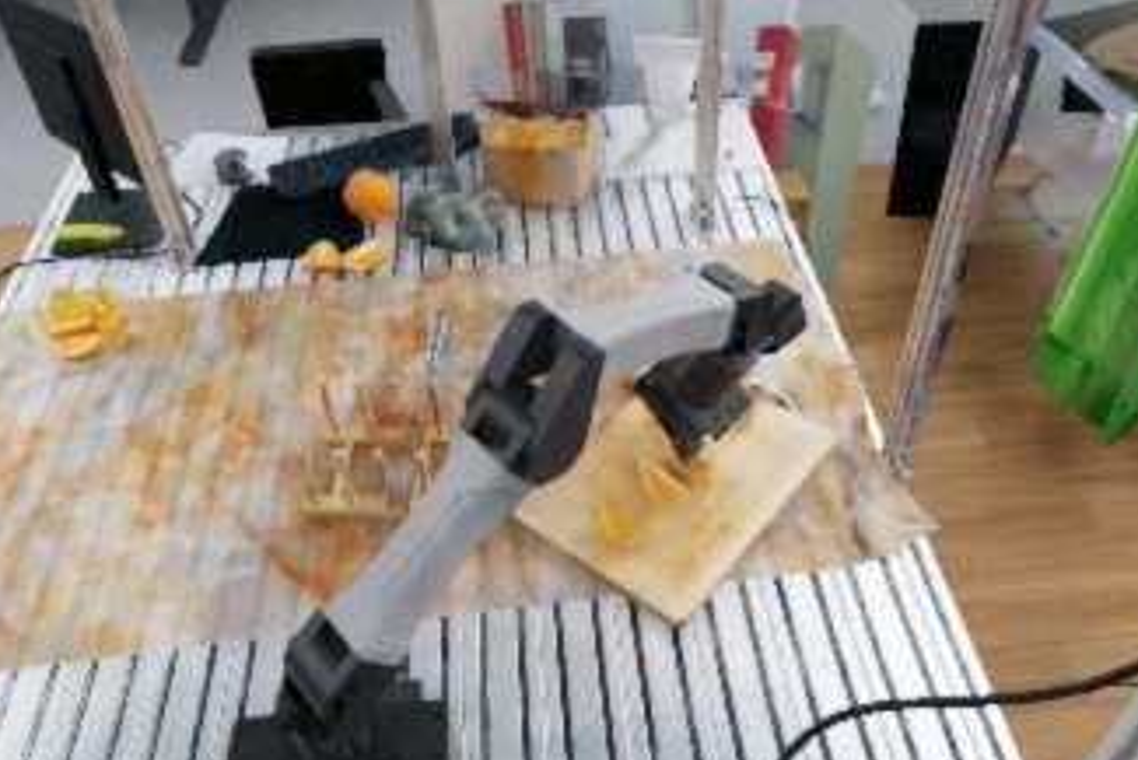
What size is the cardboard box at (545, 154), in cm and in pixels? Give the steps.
Actual span: about 19.4 cm
Edge pixels: (479, 154), (597, 154)
Span in pixels = 597 - 479 = 118 px
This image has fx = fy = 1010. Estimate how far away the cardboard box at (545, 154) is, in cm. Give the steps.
Distance from the camera = focal length * actual span / span in pixels = 1010 * 19.4 / 118 = 166.1 cm
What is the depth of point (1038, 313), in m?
2.544
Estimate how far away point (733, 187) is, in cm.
165.6
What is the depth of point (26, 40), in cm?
153.3
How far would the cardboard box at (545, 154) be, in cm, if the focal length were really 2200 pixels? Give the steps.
Distance from the camera = focal length * actual span / span in pixels = 2200 * 19.4 / 118 = 361.7 cm
